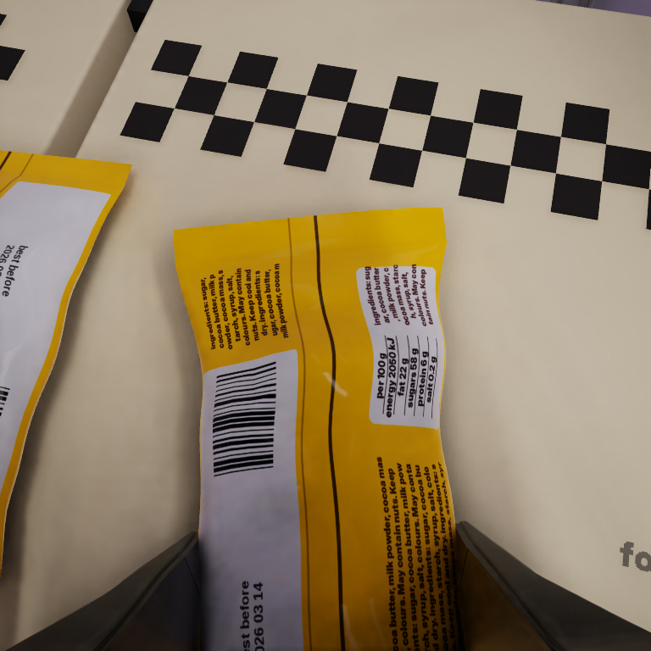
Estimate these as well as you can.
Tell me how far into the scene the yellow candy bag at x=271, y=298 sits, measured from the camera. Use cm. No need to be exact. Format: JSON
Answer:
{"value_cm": 16}
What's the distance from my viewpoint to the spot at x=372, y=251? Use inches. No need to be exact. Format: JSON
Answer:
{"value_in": 6}
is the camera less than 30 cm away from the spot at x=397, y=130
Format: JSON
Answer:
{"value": true}
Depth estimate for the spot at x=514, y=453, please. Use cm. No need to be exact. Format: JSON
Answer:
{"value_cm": 16}
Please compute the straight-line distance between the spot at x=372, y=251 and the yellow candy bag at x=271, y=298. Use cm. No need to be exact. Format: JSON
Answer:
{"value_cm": 3}
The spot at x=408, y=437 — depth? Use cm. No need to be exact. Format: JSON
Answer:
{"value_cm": 14}
